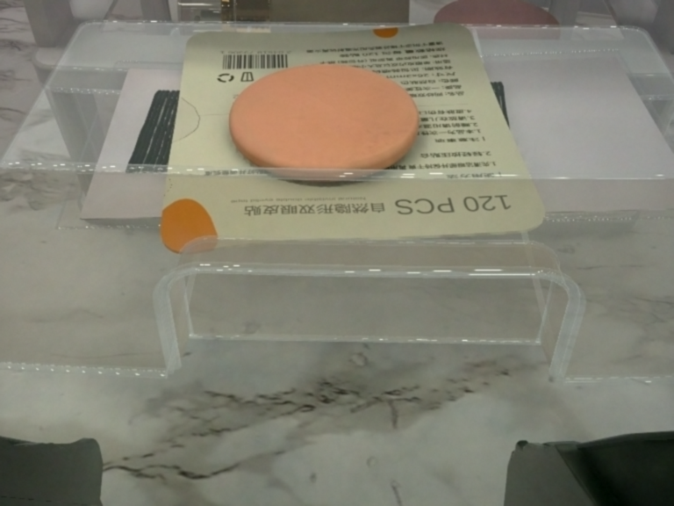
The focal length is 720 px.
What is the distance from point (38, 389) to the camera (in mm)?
243

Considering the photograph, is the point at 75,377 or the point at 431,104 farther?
the point at 75,377

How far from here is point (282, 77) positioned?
221 mm

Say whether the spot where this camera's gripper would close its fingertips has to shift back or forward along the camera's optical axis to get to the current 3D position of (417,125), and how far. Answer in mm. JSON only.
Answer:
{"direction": "forward", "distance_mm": 107}

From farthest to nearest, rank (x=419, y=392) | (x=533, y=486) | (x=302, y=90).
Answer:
(x=419, y=392) → (x=302, y=90) → (x=533, y=486)

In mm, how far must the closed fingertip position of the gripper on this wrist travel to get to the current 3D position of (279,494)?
128

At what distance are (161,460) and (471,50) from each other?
0.168 m

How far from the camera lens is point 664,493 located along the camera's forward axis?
62 mm

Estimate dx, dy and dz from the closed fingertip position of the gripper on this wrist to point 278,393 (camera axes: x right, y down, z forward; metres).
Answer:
(-0.015, 0.022, 0.144)

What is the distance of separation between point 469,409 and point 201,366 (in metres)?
0.092

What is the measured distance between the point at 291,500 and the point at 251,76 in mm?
133

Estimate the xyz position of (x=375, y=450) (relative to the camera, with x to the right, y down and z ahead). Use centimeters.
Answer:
(1.2, 6.2, 22.7)

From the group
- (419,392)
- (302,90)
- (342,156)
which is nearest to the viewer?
(342,156)

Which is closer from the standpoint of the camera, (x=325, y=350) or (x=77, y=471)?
(x=77, y=471)

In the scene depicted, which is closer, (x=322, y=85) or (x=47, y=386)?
(x=322, y=85)

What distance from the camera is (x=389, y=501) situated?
214 mm

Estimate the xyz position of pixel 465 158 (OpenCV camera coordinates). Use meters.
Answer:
(0.036, -0.026, 0.203)

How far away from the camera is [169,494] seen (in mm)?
216

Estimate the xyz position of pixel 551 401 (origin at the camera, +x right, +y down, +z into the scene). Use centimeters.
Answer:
(7.1, 4.9, 24.0)

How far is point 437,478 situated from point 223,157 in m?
0.115

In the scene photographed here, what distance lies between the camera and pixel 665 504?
0.204 feet

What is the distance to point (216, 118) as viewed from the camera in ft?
0.715

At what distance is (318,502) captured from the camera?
21.4 centimetres

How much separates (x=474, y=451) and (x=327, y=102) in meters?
0.116

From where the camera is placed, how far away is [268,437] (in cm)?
23.0

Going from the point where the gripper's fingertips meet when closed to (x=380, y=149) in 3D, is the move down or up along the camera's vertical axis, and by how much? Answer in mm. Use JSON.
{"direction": "up", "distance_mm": 52}

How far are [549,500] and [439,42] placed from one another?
0.638ft
